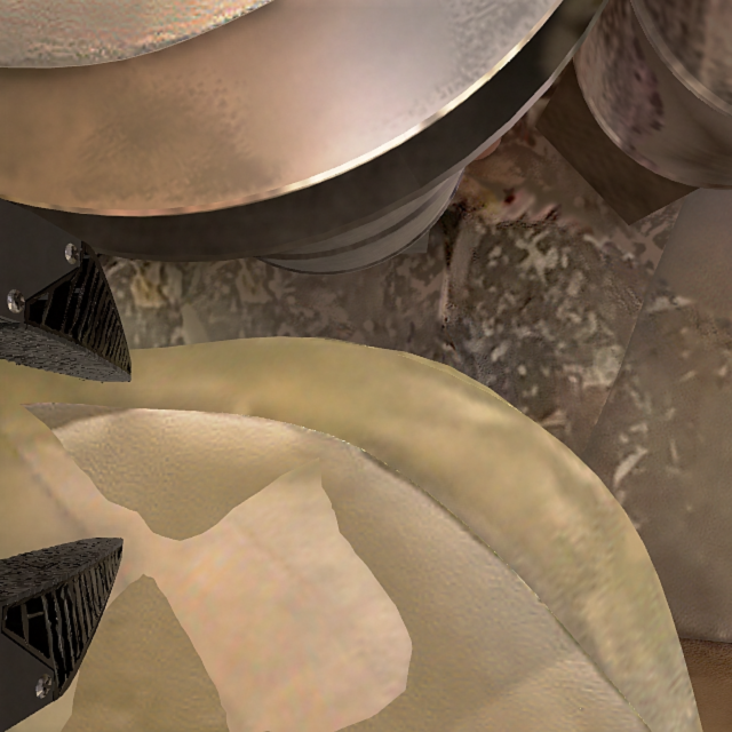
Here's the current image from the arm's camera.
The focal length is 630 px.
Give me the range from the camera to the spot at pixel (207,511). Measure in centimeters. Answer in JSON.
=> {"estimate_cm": 21.0}
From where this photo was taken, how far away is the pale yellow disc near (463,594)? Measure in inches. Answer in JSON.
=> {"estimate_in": 7.5}
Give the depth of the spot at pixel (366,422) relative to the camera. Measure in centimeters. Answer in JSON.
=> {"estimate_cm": 21.1}
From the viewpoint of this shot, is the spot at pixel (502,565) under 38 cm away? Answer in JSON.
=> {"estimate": true}
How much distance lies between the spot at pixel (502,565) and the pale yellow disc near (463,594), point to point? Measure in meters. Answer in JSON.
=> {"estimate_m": 0.016}
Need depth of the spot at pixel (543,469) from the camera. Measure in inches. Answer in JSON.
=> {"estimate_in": 8.1}
